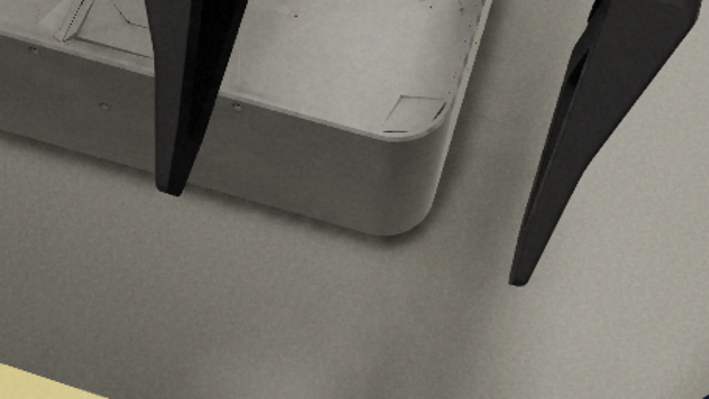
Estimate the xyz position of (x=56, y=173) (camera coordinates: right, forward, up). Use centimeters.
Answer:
(-30.0, 99.6, 2.6)

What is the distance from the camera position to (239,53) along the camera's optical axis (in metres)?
0.78

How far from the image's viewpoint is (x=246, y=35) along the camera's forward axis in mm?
790

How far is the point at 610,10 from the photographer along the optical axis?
218 mm

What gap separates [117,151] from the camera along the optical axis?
3.027 ft

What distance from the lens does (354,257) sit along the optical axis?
96.3 cm

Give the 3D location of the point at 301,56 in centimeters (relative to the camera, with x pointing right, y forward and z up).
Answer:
(-4.2, 78.0, 11.4)

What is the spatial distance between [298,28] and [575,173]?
58.5 centimetres

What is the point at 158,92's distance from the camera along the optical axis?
0.779 feet

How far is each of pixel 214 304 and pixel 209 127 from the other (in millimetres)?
202

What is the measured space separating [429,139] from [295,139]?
111mm

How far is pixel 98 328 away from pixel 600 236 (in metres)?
0.50

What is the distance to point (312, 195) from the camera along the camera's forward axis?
2.887 ft

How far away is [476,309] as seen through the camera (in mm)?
943

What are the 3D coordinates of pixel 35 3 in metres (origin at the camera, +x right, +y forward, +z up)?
(-0.256, 0.796, 0.157)

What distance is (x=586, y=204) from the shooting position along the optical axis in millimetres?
994

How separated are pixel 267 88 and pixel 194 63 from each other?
530 mm
